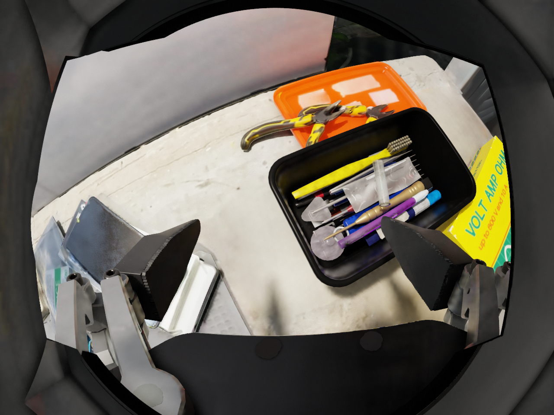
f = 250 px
Please verify whether the lens is less than 59 cm from the yellow black pliers at <309, 120>. Answer yes or no. yes
For this image, determine the depth of pixel <186, 241>. Report lengths in cm. A rough figure will do. Leave out the unit. 10
The yellow brush at <318, 183>: less than 9.8 cm from camera? Answer yes or no. no
What is the depth value of pixel <460, 251>? Report lengths in cm. A rough figure will do. Leave out the unit. 7
Camera distance of pixel <228, 309>? Report lengths in cm. A rough figure will do. Leave out the unit. 23
between pixel <432, 174> and pixel <364, 103> which is further from camera pixel <364, 103>
